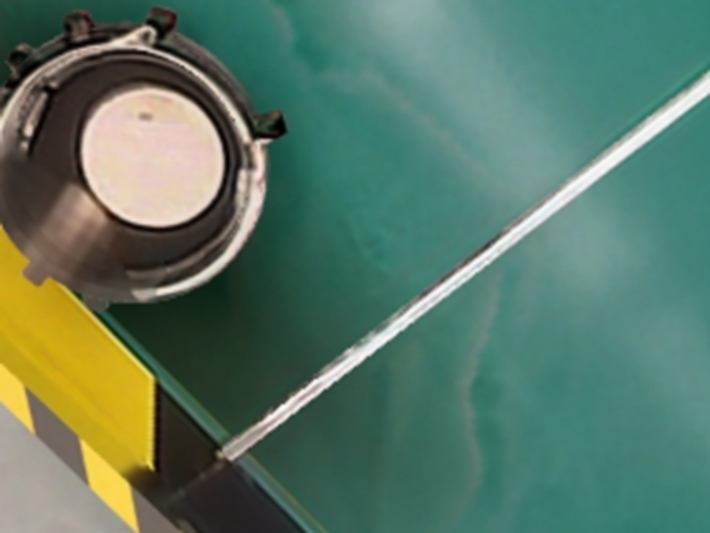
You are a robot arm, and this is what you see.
which one is more distant the spot at pixel (360,357) or the spot at pixel (51,61)

The spot at pixel (360,357).

How far does the silver watch case seen at (173,167) lie from the point of view of this shot, in inches?

Approx. 6.7 inches.

If I'm looking through this camera, how far away is the spot at pixel (238,438), in inches?

Approx. 7.4 inches.

